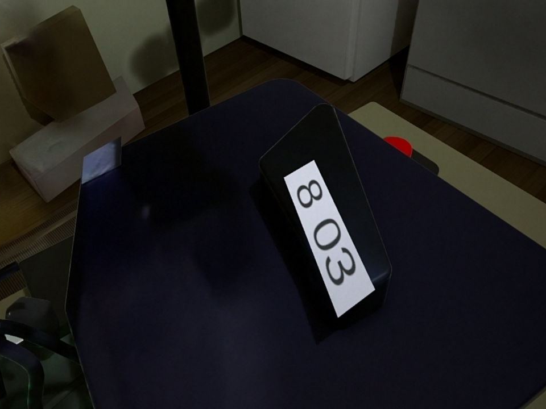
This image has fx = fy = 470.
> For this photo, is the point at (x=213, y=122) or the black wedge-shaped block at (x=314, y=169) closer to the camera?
black wedge-shaped block at (x=314, y=169)
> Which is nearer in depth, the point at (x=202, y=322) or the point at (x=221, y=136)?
point at (x=202, y=322)
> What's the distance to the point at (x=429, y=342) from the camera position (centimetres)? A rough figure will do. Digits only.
33
